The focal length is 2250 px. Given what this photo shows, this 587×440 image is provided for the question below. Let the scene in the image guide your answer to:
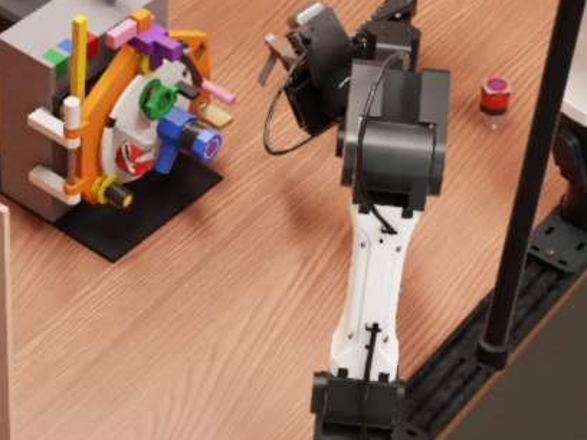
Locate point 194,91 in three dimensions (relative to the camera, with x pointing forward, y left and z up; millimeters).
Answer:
(2434, 107, 140)

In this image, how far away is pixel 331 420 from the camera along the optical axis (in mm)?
2160

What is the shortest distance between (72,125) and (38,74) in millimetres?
72

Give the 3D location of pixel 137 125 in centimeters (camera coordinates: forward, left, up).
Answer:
(244.5, 17.0, 10.3)

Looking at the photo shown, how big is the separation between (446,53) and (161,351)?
2.067ft

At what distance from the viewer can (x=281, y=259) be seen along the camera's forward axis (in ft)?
8.20

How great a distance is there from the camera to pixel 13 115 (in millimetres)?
2448

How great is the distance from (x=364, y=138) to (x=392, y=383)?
0.26 metres

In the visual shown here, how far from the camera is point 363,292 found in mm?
2082

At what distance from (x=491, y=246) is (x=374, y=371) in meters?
0.45

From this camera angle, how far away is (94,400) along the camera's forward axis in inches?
91.49

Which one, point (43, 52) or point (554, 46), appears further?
point (43, 52)

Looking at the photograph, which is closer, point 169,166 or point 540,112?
point 540,112

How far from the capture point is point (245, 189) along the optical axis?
2.58 m

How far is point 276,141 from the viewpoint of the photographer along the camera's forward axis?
104.23 inches

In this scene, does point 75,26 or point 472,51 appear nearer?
point 75,26

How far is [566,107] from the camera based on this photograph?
8.029 feet
